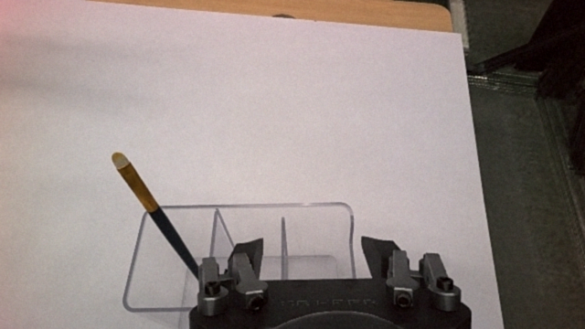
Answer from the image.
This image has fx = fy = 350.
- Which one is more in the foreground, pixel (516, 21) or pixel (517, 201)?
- Pixel (517, 201).
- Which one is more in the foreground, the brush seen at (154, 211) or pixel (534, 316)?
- The brush seen at (154, 211).
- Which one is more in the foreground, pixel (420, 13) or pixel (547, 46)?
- Pixel (420, 13).
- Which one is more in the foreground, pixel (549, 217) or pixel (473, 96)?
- Pixel (549, 217).
